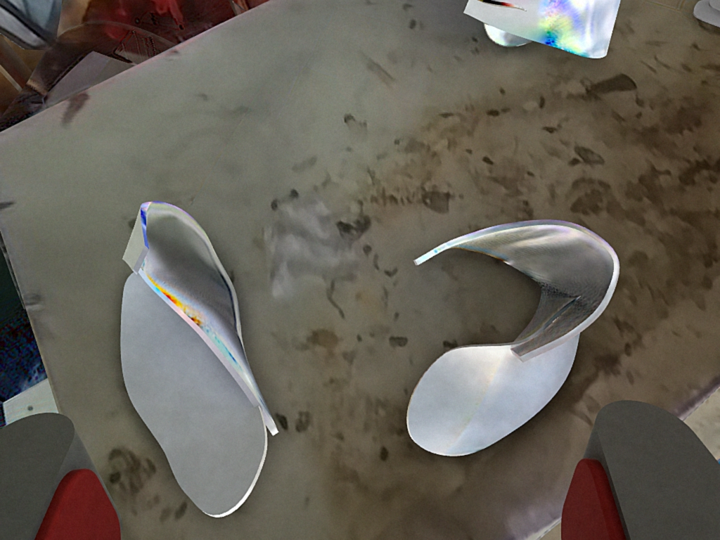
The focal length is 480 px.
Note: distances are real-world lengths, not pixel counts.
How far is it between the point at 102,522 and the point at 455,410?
0.501 feet

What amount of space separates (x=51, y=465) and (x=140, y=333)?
0.17 meters

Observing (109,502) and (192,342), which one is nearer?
(109,502)

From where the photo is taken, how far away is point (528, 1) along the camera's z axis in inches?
11.82

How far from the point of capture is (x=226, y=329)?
9.31 inches

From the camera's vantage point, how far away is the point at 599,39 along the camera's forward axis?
0.31 meters

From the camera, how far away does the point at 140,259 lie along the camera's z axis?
19.7 centimetres

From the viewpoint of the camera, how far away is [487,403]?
220 millimetres

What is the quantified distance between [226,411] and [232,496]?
42 mm

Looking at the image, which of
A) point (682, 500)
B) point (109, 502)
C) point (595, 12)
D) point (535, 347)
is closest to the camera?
point (682, 500)

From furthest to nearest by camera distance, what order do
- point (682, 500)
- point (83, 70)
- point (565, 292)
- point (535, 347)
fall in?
point (83, 70) > point (565, 292) > point (535, 347) > point (682, 500)

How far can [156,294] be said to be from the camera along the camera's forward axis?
267 mm

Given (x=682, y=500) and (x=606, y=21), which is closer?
(x=682, y=500)

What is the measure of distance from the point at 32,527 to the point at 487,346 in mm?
178

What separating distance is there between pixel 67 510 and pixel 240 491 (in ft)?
0.34

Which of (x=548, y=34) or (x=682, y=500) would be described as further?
(x=548, y=34)

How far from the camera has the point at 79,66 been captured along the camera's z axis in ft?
4.44

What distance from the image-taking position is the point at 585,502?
0.308 feet

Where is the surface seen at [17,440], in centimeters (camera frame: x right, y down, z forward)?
(-7.1, 3.5, 10.0)

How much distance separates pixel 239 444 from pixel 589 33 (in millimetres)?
316

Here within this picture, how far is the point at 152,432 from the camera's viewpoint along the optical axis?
227mm

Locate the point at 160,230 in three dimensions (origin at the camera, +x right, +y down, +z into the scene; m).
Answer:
(-0.096, -0.019, 0.231)

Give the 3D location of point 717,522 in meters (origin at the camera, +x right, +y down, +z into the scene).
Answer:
(0.060, 0.042, 0.080)
